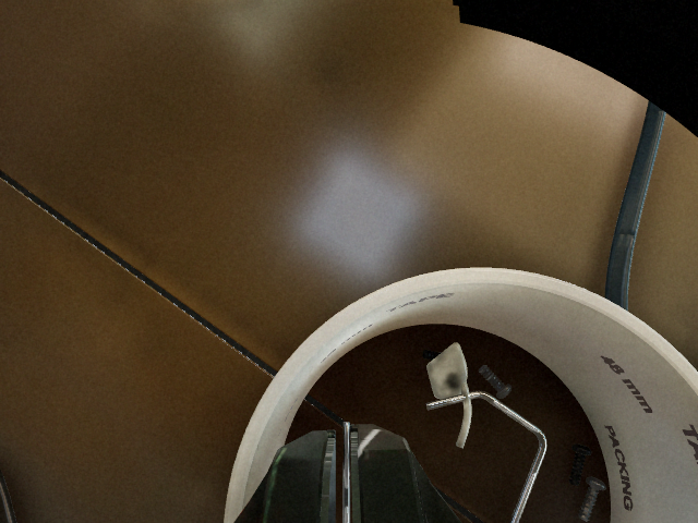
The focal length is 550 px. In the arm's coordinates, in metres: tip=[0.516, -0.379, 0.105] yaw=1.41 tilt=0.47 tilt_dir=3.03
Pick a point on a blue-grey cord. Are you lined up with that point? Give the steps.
Blue-grey cord: pixel (618, 272)
Where the gripper would land: (349, 431)
Offset right in the image ≈ 0.068 m
Offset up in the image ≈ 0.038 m
Image right, in the arm's axes = (cos(yaw), sin(yaw)) = (cos(1.41), sin(1.41)) = (0.160, 0.987)
Image up, in the arm's axes = (-sin(yaw), cos(yaw)) = (-0.987, 0.160)
Move = offset right · image right + offset up · image up = 0.068 · (0.160, 0.987) + 0.038 · (-0.987, 0.160) = (-0.027, 0.073) m
New position = tip + move = (0.516, -0.379) + (-0.027, 0.073) = (0.489, -0.306) m
Length of the move = √((-0.027)² + 0.073²) = 0.078 m
Lined up (within 0.02 m)? 0.078 ≥ 0.02, so no
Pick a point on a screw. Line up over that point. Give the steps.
Screw: pixel (590, 502)
Where the gripper would land: (349, 431)
Offset right in the image ≈ 0.057 m
Offset up in the image ≈ -0.016 m
Image right, in the arm's axes = (cos(yaw), sin(yaw)) = (cos(1.41), sin(1.41)) = (0.160, 0.987)
Image up, in the arm's axes = (-sin(yaw), cos(yaw)) = (-0.987, 0.160)
Move = offset right · image right + offset up · image up = 0.057 · (0.160, 0.987) + (-0.016) · (-0.987, 0.160) = (0.025, 0.054) m
New position = tip + move = (0.516, -0.379) + (0.025, 0.054) = (0.541, -0.325) m
Length of the move = √(0.025² + 0.054²) = 0.060 m
Lined up to begin with (within 0.02 m)? 0.060 ≥ 0.02, so no
